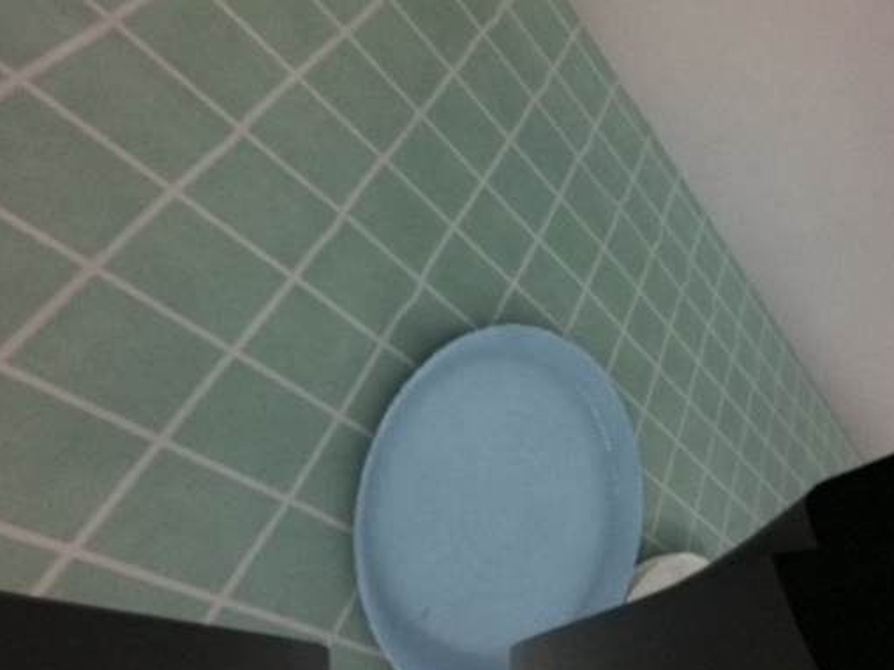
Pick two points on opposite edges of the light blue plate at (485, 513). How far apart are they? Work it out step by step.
Physical size ~ 18.3 cm
Edges: (370, 627), (617, 393)
Size in pixels = sqrt((617 - 370)**2 + (627 - 393)**2) = 340 px
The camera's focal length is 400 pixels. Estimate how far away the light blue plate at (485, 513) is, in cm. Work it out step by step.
Depth = focal length * physical size / size in pixels = 400 * 18.3 / 340 = 21.5 cm
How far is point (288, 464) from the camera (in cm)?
15.6
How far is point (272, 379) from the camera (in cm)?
15.6
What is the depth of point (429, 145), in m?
0.21
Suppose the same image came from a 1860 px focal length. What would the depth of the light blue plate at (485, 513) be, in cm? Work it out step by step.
Depth = focal length * physical size / size in pixels = 1860 * 18.3 / 340 = 100.1 cm
